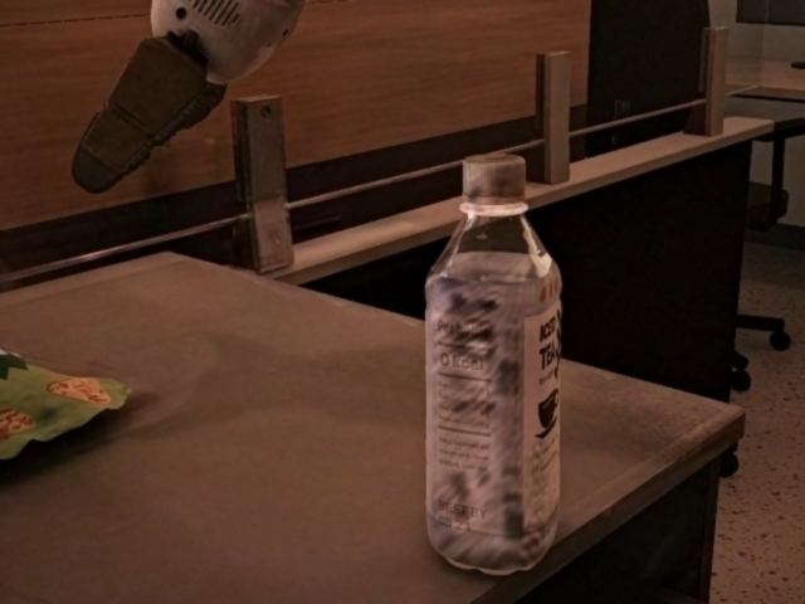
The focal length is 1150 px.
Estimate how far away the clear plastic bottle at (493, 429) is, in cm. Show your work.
True size ~ 18.2 cm
Edge pixels: (493, 205), (493, 575)
Size in pixels = 575 - 205 = 370 px
Depth = focal length * true size / size in pixels = 1150 * 18.2 / 370 = 56.6 cm
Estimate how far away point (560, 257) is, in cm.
192.5
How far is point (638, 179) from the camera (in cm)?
208.2
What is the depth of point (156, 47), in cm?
67.4
